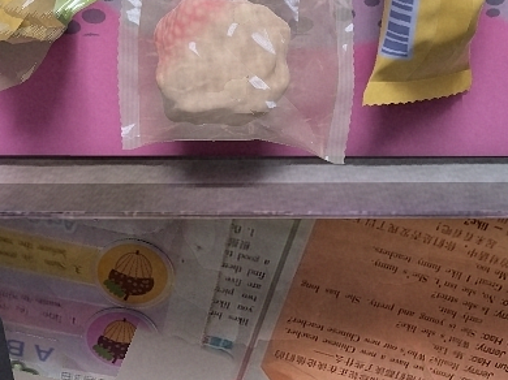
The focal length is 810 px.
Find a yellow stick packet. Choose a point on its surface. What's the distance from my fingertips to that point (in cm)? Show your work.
Where the fingertips would meet: at (281, 350), depth ≈ 12.0 cm
Yellow stick packet: at (433, 51), depth ≈ 22.5 cm
Ahead = object depth − fingertip depth = 22.5 − 12.0 = 10.5 cm
Right of the fingertips ≈ 4.5 cm
Down from the fingertips ≈ -7.6 cm
Straight-line distance = √(ahead² + right² + down²) = √(10.5² + 4.5² + (-7.6)²) = 13.7 cm
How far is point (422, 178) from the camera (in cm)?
25.5
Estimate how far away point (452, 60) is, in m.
0.234
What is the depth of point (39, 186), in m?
0.252
